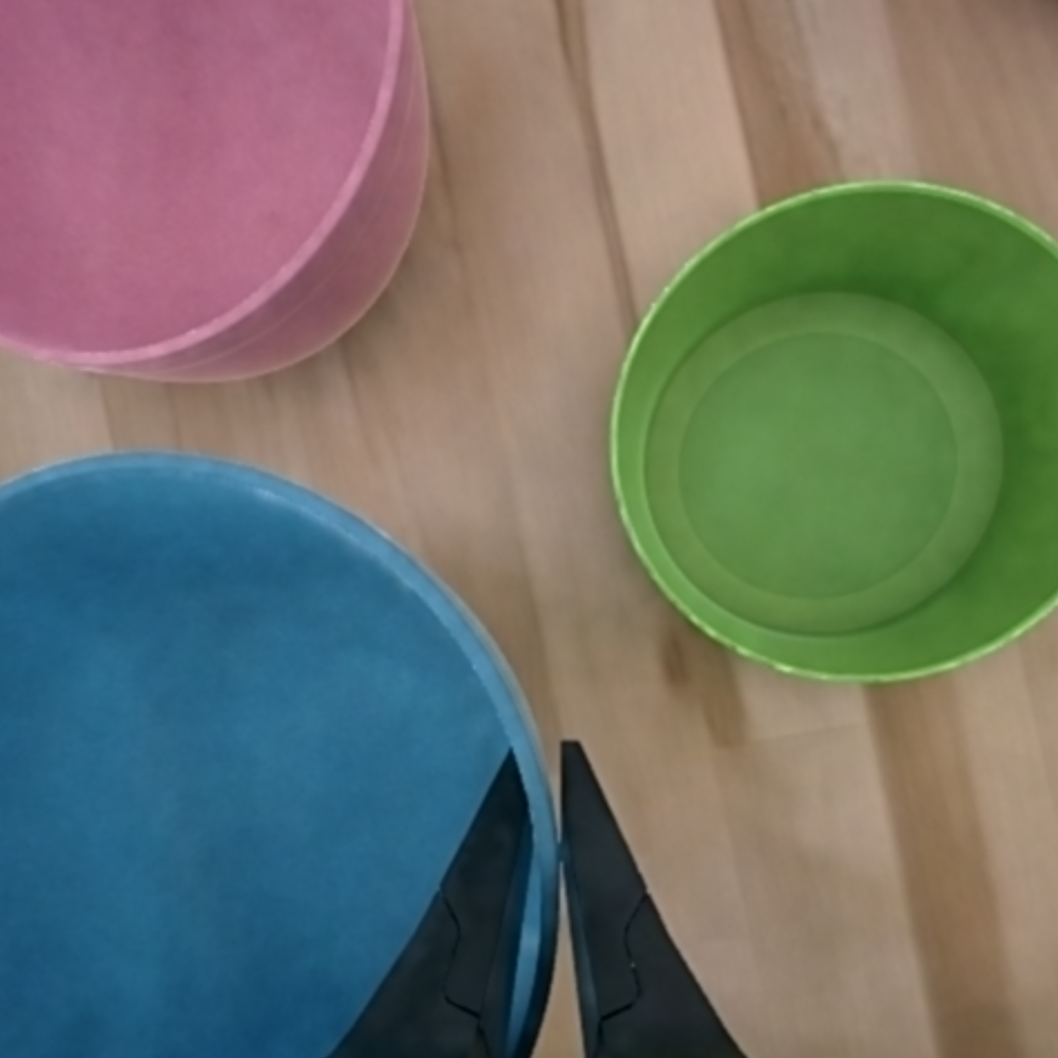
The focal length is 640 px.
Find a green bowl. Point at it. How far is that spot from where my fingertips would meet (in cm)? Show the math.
Where the fingertips would meet: pixel (540, 764), depth ~ 12.6 cm
Green bowl: pixel (775, 478), depth ~ 19.5 cm
Ahead = object depth - fingertip depth = 19.5 - 12.6 = 6.9 cm
Right of the fingertips ~ 7.1 cm
Down from the fingertips ~ -6.9 cm
Straight-line distance = sqrt(ahead**2 + right**2 + down**2) = sqrt(6.9**2 + 7.1**2 + (-6.9)**2) = 12.1 cm
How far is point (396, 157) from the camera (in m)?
0.149
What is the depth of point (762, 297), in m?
0.186
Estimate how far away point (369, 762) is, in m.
0.178
